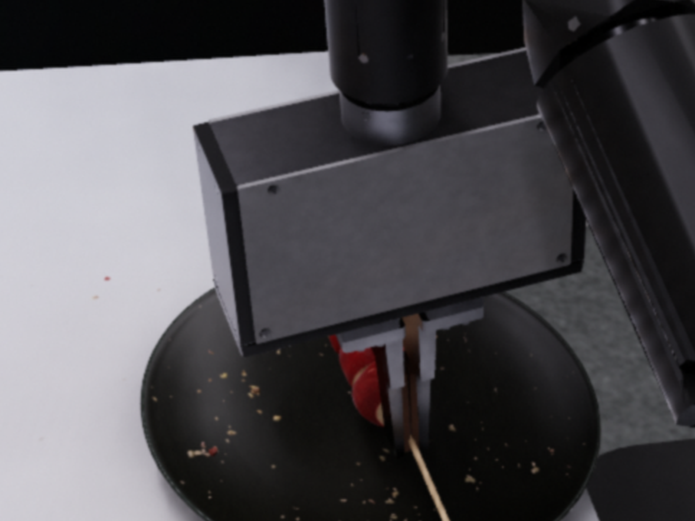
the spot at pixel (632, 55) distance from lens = 0.563 m
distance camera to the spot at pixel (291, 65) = 1.106 m
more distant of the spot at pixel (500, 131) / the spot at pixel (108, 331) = the spot at pixel (108, 331)
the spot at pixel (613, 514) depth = 1.250 m
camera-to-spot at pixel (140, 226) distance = 0.984 m
